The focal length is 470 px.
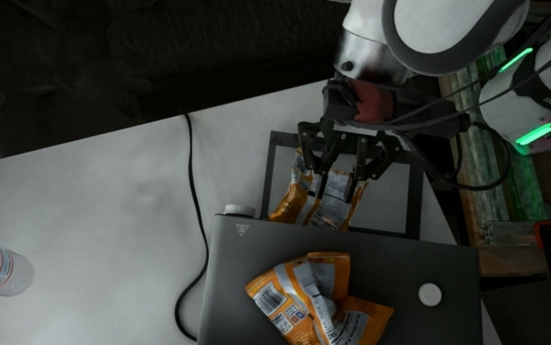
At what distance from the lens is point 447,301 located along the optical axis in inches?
23.40

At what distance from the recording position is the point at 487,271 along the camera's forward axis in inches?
32.63

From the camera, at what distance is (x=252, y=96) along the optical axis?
1.713m

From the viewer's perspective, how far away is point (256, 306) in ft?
1.830

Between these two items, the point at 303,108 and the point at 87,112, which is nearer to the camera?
the point at 303,108

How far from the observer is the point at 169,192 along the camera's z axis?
79.5 centimetres

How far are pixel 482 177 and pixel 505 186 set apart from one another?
3.17 inches

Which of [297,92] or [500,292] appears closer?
[297,92]

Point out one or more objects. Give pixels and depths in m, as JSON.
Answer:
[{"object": "crumpled orange snack bag", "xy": [322, 296], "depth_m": 0.516}, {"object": "loose bottle cap", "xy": [429, 297], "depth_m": 0.584}, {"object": "power cable", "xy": [191, 338], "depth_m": 0.718}]

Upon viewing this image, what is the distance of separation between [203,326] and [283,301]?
9.8cm

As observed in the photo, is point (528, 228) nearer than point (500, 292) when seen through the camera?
Yes

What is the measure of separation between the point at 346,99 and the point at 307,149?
0.429 feet

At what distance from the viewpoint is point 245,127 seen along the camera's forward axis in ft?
2.804

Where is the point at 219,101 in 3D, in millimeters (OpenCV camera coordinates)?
(-201, -258, 1687)

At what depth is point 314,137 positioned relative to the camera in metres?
0.583

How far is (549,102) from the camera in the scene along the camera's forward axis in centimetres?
75.0

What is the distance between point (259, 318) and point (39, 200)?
0.437 meters

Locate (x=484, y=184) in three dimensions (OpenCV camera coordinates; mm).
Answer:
(376, 21, 843)
